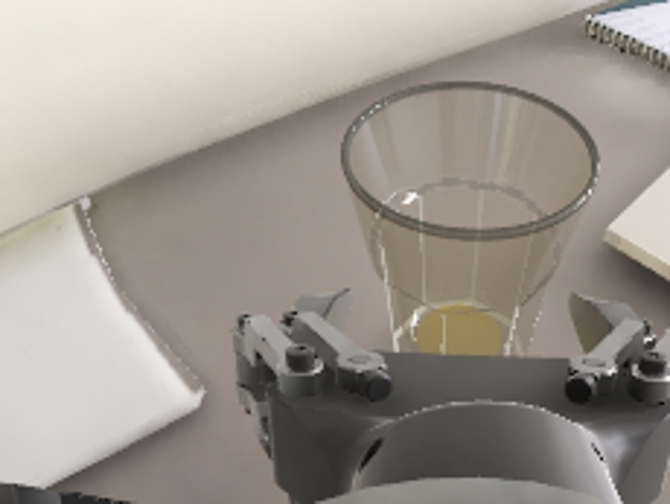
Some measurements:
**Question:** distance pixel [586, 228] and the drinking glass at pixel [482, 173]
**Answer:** 122 mm or so.

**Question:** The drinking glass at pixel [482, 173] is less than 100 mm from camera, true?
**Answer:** no

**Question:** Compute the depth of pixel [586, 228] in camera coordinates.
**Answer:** 330 mm, roughly.

